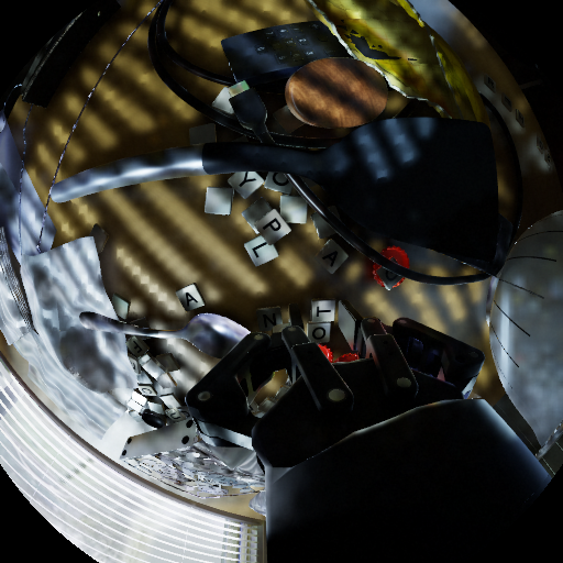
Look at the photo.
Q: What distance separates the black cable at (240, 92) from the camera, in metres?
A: 0.108 metres
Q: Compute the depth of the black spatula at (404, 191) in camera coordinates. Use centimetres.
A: 12.0 centimetres
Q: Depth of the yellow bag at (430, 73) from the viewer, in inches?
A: 4.0 inches
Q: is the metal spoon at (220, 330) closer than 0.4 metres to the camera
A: Yep
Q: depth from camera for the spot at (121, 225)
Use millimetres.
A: 150 millimetres
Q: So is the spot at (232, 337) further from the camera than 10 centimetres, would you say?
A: Yep
